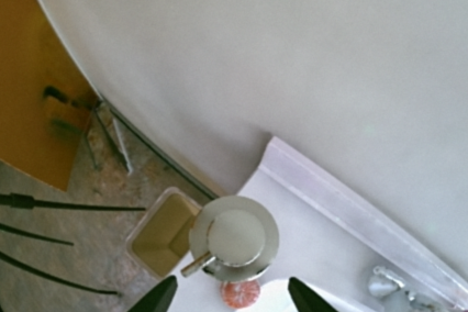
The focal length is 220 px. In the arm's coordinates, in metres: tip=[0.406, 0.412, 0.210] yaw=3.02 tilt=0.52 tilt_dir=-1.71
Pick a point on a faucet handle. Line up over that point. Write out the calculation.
Faucet handle: at (388, 285)
Spot straight below the gripper: (233, 267)
Error right in the image ≈ 0.195 m
Error up in the image ≈ -0.047 m
Image right, in the arm's axes = (cos(yaw), sin(yaw)) = (cos(3.02), sin(3.02)) = (-0.993, 0.121)
Image up, in the arm's axes = (-sin(yaw), cos(yaw)) = (-0.121, -0.993)
Move = error right × image right + error up × image up = 0.195 × (-0.993, 0.121) + (-0.047) × (-0.121, -0.993) = (-0.188, 0.070) m
Target = tip + move = (0.406, 0.412) + (-0.188, 0.070) = (0.218, 0.482) m
Length of the move = √((-0.188)² + 0.070²) = 0.201 m
Already lined up (within 0.02 m)? 0.201 ≥ 0.02, so no
